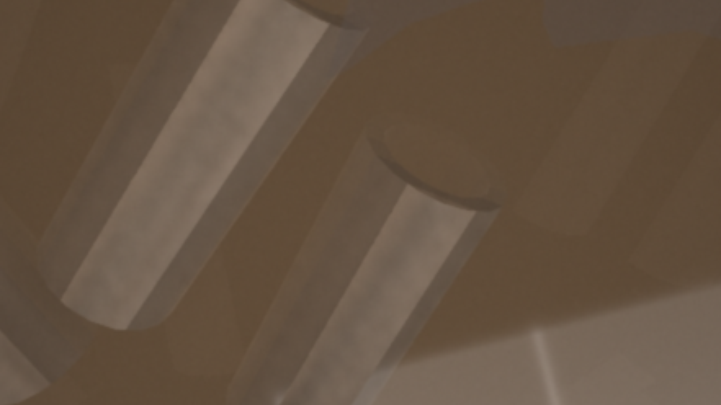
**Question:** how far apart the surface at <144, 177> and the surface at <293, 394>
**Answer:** 0.03 m

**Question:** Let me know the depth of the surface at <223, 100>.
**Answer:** 0.09 m

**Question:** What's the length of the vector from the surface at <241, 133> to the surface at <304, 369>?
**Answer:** 0.03 m

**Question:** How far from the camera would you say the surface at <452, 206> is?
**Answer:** 0.09 m

